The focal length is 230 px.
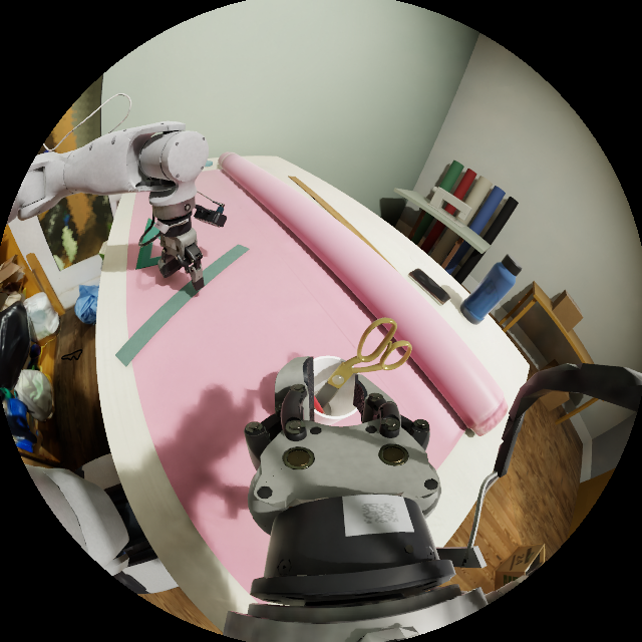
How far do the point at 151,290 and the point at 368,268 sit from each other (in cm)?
49.5

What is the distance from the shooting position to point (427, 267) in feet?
2.541

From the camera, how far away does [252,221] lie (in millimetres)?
667

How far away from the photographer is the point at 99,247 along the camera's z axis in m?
1.037

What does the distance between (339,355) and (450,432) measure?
0.285 meters

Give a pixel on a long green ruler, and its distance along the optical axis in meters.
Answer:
(133,345), 0.317 meters

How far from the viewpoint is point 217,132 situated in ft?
3.456

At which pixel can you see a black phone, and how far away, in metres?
(433, 289), 0.664 metres

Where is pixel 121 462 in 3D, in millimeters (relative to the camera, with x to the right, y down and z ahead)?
(-300, 214, 198)

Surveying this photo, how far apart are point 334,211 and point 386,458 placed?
93.7 cm

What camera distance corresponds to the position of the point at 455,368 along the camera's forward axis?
384mm

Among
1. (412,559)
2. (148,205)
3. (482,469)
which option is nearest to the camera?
(412,559)

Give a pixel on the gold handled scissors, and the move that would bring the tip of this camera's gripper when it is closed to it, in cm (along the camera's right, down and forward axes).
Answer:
(321, 394), offset (-0.9, 5.2, 11.8)

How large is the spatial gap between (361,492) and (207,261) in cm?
56.8

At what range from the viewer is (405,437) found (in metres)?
0.088

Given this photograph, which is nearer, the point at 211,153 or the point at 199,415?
the point at 199,415

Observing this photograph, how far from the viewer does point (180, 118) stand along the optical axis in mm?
817

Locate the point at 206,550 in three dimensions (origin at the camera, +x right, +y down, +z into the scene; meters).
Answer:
(-0.156, 0.311, 0.165)

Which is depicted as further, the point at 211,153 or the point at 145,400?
the point at 211,153

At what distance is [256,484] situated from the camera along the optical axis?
65 mm

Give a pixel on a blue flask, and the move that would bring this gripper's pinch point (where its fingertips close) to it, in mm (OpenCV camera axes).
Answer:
(488, 301), offset (492, -107, 372)
